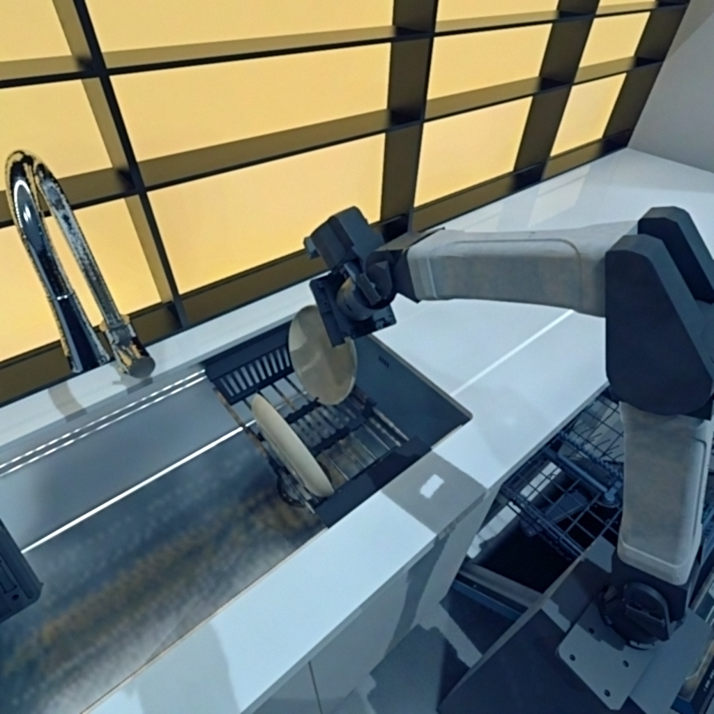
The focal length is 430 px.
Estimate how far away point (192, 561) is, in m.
0.763
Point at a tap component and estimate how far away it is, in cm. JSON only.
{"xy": [141, 358], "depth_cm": 68.7}
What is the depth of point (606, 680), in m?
0.457
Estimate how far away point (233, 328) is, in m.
0.864
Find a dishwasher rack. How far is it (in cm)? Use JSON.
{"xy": [609, 492], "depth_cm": 94.6}
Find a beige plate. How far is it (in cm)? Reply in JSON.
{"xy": [288, 451], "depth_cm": 58.8}
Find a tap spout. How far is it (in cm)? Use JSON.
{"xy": [70, 314], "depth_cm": 45.9}
